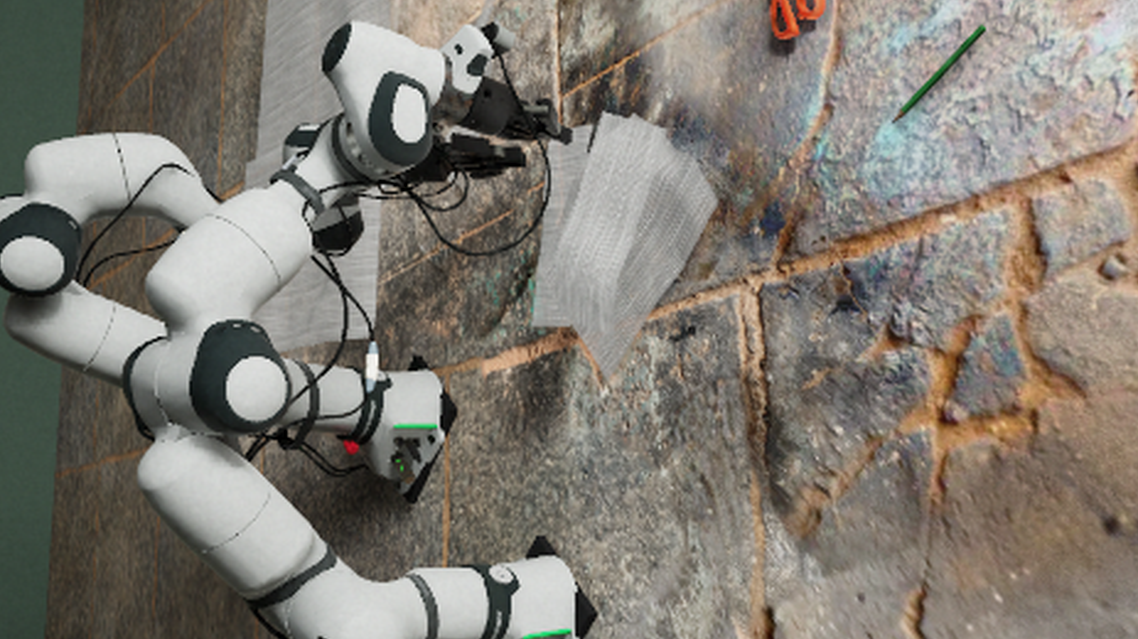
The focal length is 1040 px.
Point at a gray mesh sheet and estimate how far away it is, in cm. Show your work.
Location: (672, 217)
Edge pixels: (592, 358), (695, 163)
Size in pixels = √((695 - 592)² + (358 - 163)²) = 221 px
Actual size ≈ 31.6 cm
Depth = focal length · actual size / size in pixels = 1040 · 31.6 / 221 = 148.7 cm
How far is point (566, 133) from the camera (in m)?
1.51
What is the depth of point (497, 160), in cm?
162.3
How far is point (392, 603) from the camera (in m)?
1.25
